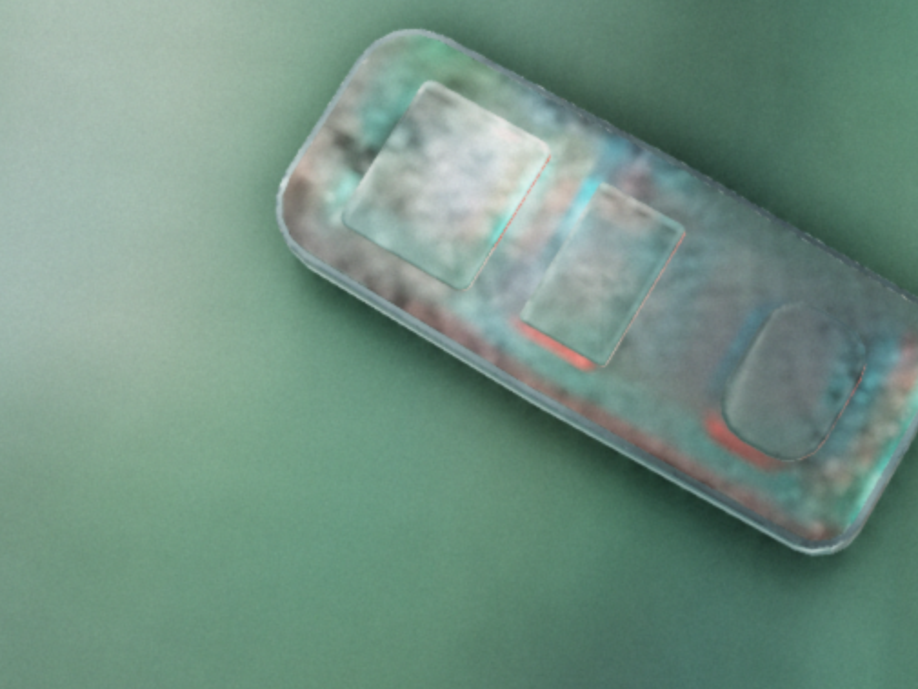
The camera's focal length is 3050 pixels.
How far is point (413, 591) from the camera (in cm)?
51.9
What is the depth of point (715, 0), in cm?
54.5
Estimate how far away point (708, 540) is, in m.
0.516
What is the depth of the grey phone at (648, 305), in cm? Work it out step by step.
True size ~ 11.6 cm
Edges: (320, 118), (905, 452)
Size in the image = sqrt((905 - 320)**2 + (452 - 118)**2) = 674 px
Depth = focal length * true size / size in the image = 3050 * 11.6 / 674 = 52.5 cm
